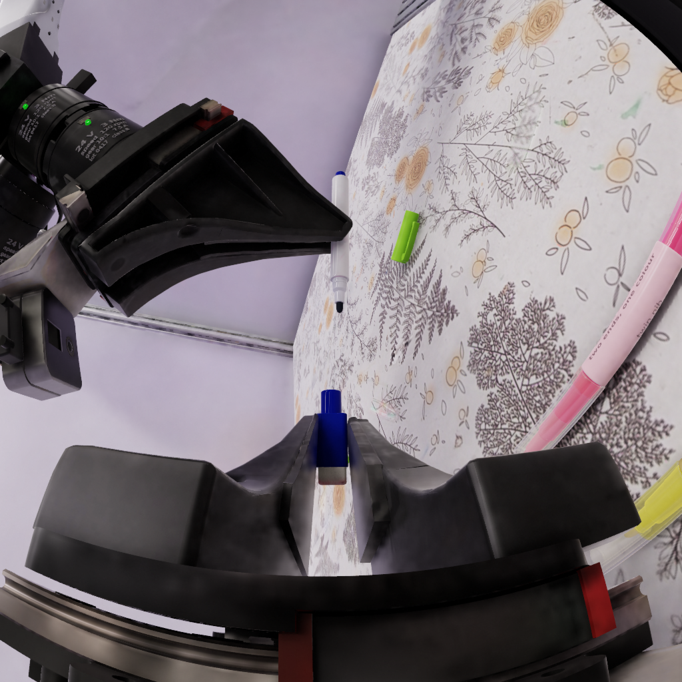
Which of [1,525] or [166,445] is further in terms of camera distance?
[166,445]

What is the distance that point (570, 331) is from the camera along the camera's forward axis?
112mm

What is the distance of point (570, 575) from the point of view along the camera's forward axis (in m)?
0.02

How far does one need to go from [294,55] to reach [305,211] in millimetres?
569

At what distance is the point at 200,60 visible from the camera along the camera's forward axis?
470 mm

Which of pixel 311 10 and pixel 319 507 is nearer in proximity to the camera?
pixel 319 507

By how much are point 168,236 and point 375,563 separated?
14.2cm

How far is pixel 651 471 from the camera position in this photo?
0.07m

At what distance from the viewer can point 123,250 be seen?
0.369 ft

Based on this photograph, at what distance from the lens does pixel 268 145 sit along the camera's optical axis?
0.494 feet

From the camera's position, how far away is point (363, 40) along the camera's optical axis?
48.6 cm

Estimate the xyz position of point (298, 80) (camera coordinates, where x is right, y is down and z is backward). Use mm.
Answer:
(-79, -480, -524)

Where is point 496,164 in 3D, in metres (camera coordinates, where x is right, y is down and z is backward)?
(0.088, -0.099, -0.168)

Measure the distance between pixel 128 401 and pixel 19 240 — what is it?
1.727 ft

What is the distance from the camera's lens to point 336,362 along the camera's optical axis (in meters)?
0.42

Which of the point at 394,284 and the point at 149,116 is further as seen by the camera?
the point at 149,116

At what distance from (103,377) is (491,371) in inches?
27.90

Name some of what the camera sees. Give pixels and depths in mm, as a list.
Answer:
- pink cylinder (538, 438): 105 mm
- white pen (338, 282): 164 mm
- blue pen cap (333, 420): 142 mm
- green pen cap (403, 254): 265 mm
